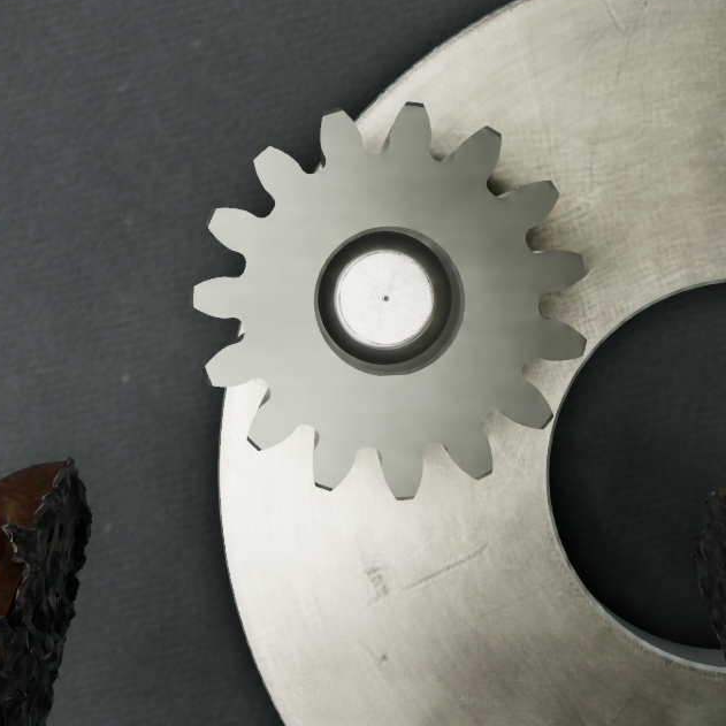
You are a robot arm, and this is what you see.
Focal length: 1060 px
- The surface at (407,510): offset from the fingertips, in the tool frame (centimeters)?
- Right 0.4 cm, down 2.1 cm, forward 3.1 cm.
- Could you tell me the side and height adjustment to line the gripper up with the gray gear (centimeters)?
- Right 1.0 cm, up 1.6 cm.
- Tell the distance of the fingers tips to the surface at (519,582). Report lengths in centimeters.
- 4.4 cm.
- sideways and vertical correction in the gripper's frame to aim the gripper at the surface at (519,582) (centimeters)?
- Right 1.9 cm, down 2.9 cm.
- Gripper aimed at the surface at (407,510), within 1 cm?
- No.
